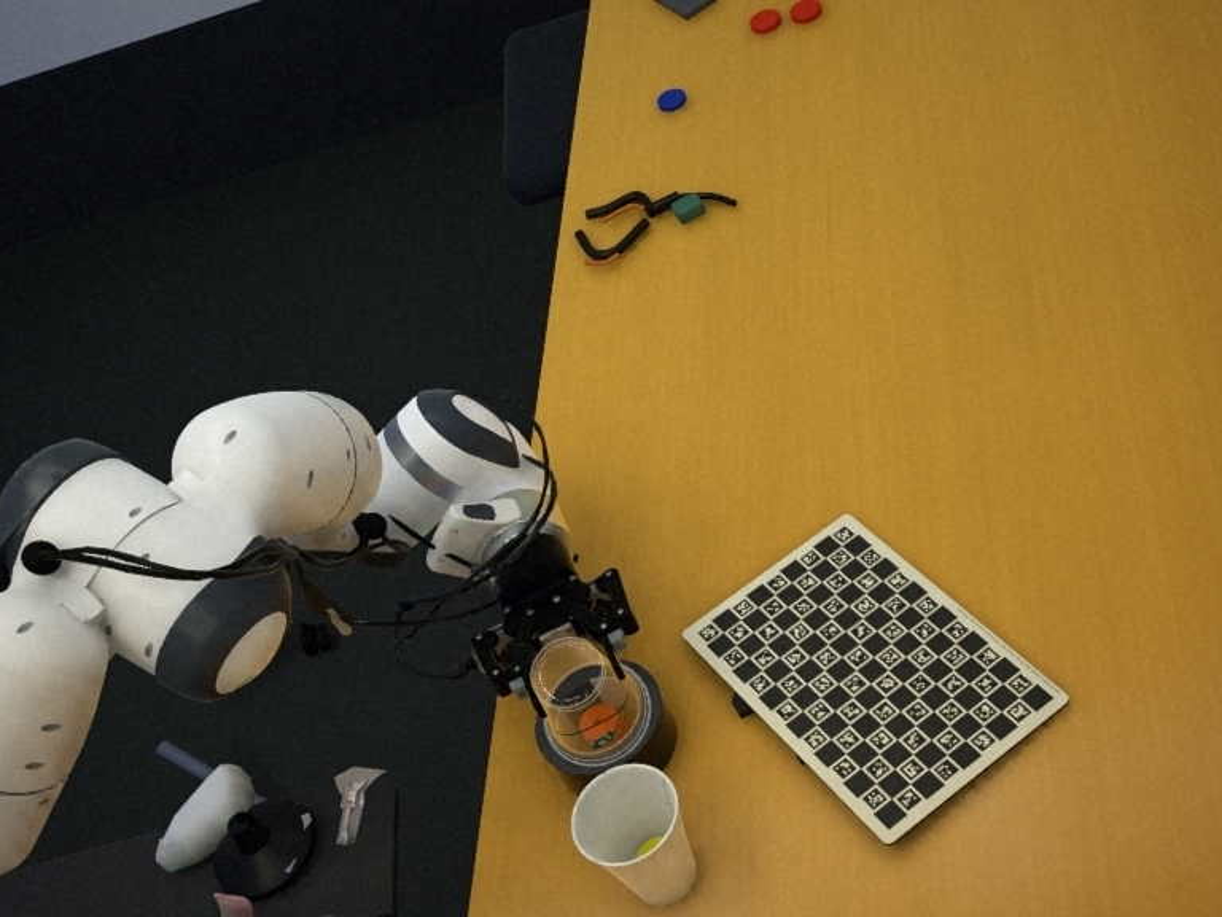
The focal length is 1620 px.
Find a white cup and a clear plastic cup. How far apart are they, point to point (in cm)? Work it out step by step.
White cup: at (626, 790), depth ≈ 132.0 cm
Clear plastic cup: at (586, 717), depth ≈ 131.9 cm
Gap in the image plane ≈ 6.8 cm
Depth gap = 132.0 − 131.9 = 0.1 cm
Straight-line distance = √(gap in the image plane² + depth gap²) = √(6.8² + 0.1²) = 6.8 cm
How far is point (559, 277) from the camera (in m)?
1.908
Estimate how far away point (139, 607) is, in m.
1.071
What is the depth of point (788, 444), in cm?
162.7
